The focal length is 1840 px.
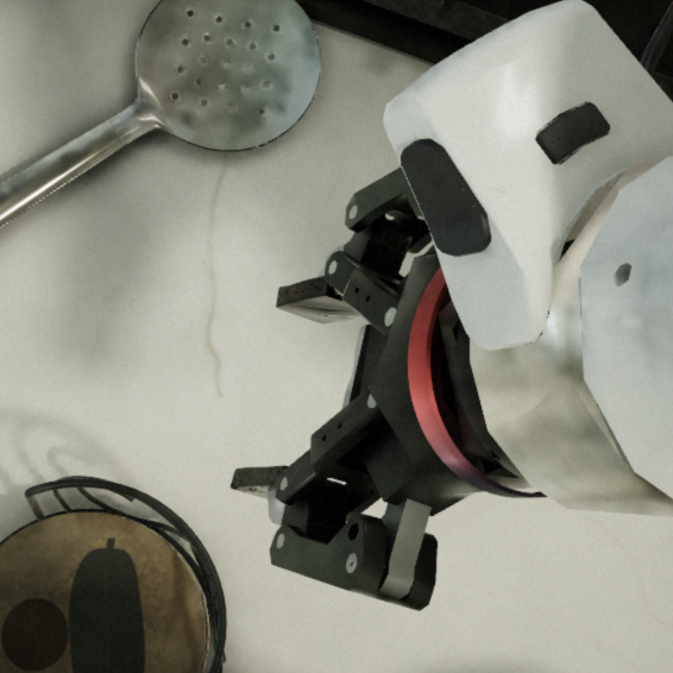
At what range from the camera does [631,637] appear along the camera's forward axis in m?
0.79

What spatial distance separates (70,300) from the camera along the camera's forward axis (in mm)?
816

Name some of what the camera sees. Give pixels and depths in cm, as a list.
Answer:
- stove grate [413,4]: 82.5 cm
- metal skimmer [295,49]: 83.6 cm

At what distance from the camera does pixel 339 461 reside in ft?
1.87

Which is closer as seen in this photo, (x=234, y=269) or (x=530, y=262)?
(x=530, y=262)

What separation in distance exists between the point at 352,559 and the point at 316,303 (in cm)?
11.7

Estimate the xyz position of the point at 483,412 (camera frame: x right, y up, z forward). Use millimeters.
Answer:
(37, -19, 467)

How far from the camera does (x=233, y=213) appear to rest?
82.5 cm

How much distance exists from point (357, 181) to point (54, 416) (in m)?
0.17

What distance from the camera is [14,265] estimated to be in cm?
81.8

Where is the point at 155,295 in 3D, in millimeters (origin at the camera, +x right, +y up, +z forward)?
(-80, 18, 817)

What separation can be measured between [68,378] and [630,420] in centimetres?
42.9

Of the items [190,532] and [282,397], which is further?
[282,397]

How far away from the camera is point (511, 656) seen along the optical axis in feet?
2.60

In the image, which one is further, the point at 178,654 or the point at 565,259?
the point at 178,654

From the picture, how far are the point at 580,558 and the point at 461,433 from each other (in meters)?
0.32

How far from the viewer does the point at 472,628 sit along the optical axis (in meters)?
0.79

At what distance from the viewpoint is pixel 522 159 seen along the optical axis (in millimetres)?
445
